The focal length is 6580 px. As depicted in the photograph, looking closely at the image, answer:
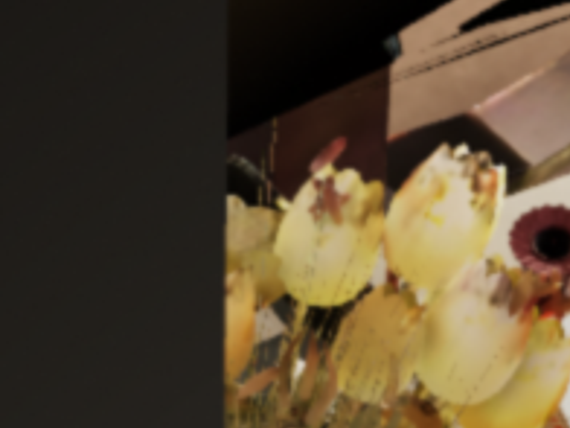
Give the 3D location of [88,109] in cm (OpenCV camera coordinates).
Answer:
(-6.5, -3.5, 218.2)

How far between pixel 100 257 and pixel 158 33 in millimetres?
111

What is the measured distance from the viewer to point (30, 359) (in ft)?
7.463

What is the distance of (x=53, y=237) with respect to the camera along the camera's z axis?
2.227m

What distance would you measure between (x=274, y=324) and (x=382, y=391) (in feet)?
1.944

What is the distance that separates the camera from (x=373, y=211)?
2.880 meters

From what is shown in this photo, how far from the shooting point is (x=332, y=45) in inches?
89.32

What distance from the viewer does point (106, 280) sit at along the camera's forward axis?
226.0 cm

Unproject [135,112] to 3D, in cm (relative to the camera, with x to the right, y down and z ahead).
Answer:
(-5.0, -3.4, 219.5)

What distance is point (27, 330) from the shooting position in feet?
7.418

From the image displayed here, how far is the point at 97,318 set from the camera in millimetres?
2274

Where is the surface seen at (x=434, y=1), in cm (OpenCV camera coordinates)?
(5.2, -7.4, 228.1)

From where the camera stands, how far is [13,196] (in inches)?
86.60

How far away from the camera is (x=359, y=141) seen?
14.695 ft
